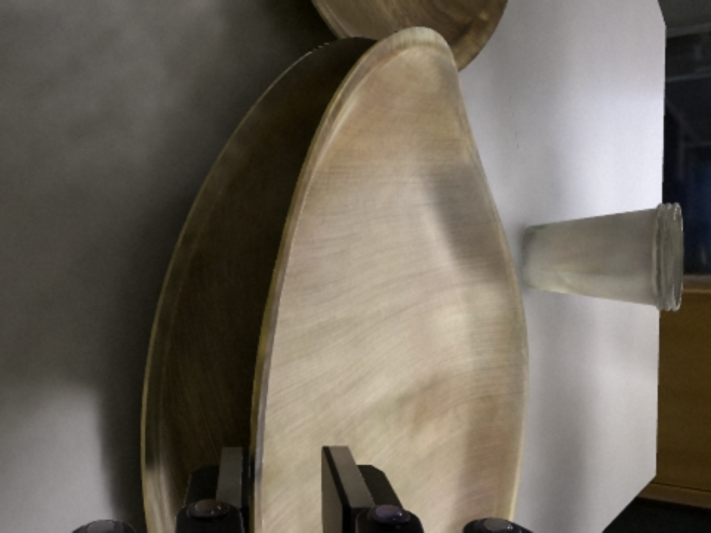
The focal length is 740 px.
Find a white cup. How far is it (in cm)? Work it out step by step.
Pixel: (639, 271)
Edge pixels: (521, 256), (682, 256)
Size in pixels = 682 − 521 = 161 px
True size ≈ 11.3 cm
Depth = focal length × true size / size in pixels = 740 × 11.3 / 161 = 51.9 cm
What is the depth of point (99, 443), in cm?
20.0
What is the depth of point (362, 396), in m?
0.28
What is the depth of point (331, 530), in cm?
16.0
